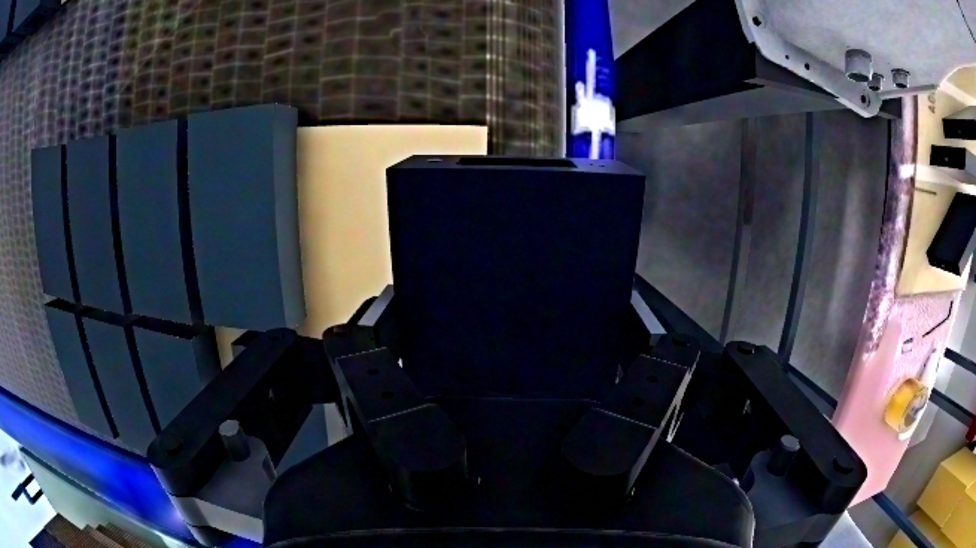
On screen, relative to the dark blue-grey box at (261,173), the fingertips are lower.
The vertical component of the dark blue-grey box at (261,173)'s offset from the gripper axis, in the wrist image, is 0.05 m up.
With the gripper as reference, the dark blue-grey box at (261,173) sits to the left.
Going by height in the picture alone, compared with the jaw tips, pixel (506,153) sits higher.
